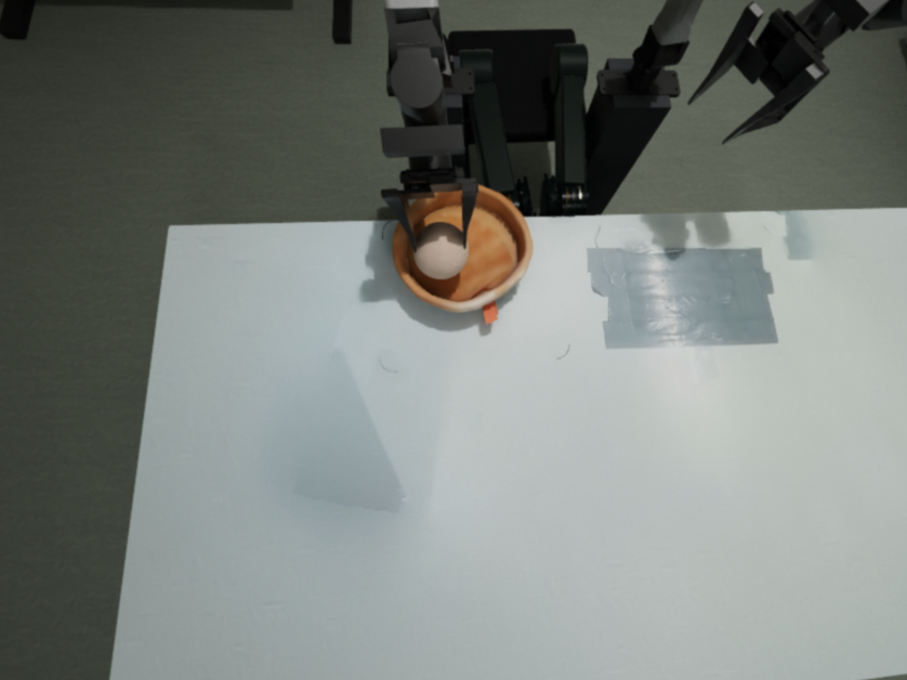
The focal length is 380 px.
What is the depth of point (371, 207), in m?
1.53
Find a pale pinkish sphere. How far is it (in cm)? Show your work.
Position in the image: (437, 263)
Opposite edges: (441, 222), (441, 279)
Apparent size = 279 − 222 = 57 px
Physical size ≈ 8.5 cm
Depth = focal length × physical size / apparent size = 380 × 8.5 / 57 = 56.7 cm
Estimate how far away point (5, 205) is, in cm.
142.9
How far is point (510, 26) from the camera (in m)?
1.78
